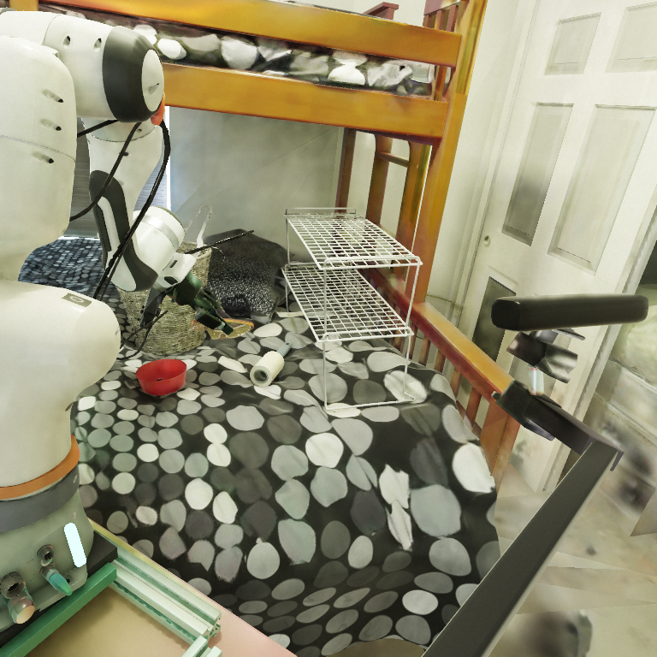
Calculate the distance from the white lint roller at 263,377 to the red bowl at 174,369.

Looks like 0.23 meters.

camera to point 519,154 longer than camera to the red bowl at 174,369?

yes

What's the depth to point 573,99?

I'd say 1.94 meters.

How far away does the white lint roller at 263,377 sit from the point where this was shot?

1.27 meters.

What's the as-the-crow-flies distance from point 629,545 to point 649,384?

It comes to 0.66 meters.

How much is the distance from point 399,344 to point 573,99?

About 1.26 meters apart.

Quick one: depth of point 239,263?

It's about 1.68 meters away.

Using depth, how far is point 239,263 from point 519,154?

About 1.46 meters.

